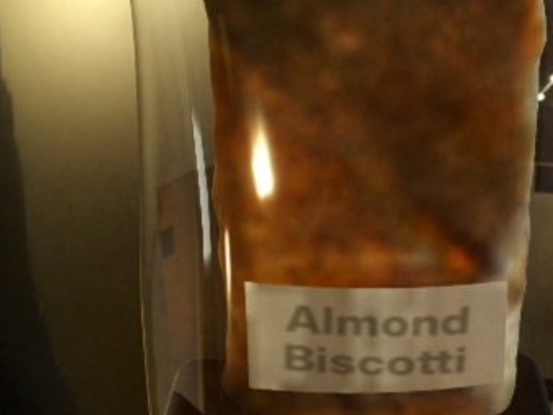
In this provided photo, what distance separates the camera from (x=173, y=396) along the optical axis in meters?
0.10

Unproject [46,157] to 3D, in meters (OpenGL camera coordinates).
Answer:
(-0.033, 0.007, -0.166)

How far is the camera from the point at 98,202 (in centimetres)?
16.9

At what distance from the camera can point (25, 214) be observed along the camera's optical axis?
17.1 centimetres

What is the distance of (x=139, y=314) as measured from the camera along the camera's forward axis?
0.587ft

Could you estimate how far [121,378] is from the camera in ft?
0.61

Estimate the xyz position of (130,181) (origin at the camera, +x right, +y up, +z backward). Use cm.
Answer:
(-2.1, 0.4, -16.7)

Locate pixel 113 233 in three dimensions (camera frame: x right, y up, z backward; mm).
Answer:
(-24, -4, -172)

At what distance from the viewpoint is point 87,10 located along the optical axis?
15.4cm

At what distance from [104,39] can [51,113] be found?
1.4 cm

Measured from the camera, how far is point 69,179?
0.17 m

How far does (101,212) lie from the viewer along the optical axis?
170 mm

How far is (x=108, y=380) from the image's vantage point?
186 millimetres
